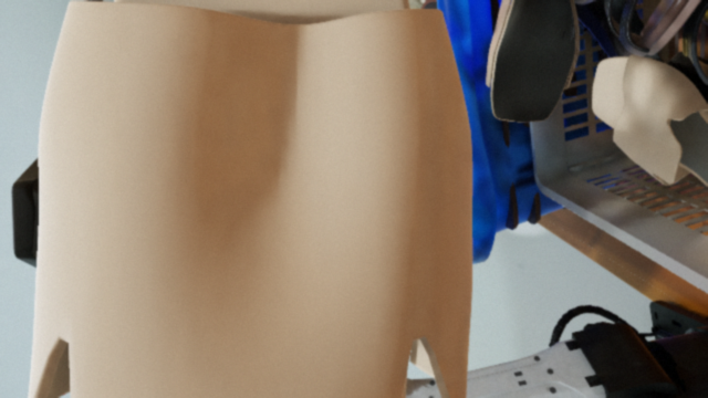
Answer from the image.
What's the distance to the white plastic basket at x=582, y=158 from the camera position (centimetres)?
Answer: That's 49.1 cm.
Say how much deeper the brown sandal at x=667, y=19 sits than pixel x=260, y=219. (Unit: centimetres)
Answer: My estimate is 16.9 cm.
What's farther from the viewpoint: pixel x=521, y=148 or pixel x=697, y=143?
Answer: Pixel x=521, y=148 is more distant.
